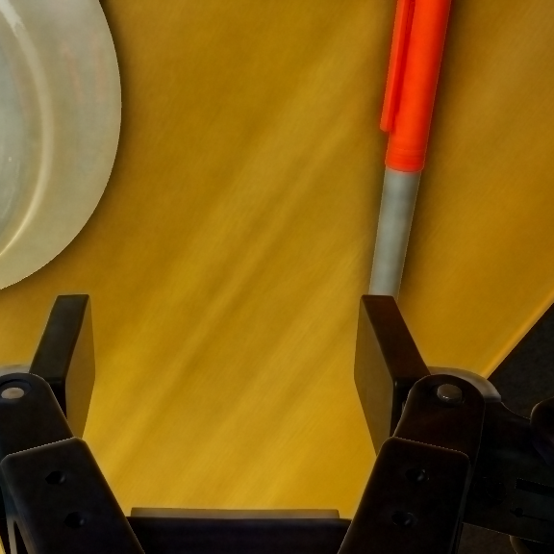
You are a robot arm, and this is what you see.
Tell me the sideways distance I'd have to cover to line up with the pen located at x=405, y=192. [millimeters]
That's 60 mm to the right.
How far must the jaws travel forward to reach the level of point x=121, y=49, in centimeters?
9.8 cm along the approach axis.
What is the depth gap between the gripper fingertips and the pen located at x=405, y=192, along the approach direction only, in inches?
Around 3.4 in forward.
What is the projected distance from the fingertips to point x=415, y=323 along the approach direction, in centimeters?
9.9 cm in the pointing direction.
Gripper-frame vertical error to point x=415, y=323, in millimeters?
The gripper's vertical error to point x=415, y=323, expressed in its own frame, is 52 mm down.
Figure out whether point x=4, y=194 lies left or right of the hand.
Left, I think.
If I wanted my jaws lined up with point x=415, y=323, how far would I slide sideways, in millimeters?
72 mm to the right to line up with point x=415, y=323.
